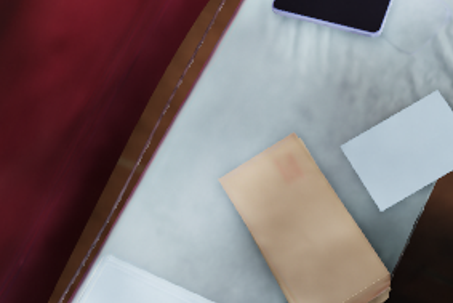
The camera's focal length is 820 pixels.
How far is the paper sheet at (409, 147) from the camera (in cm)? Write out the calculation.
Physical span ~ 10.3 cm
Edge pixels: (392, 117), (429, 182)
Apparent span = sqrt((429 - 392)**2 + (182 - 117)**2) = 75 px
Distance = focal length * physical span / apparent span = 820 * 10.3 / 75 = 112.6 cm
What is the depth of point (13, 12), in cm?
119.4
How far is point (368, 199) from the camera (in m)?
1.061
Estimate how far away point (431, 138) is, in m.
1.069
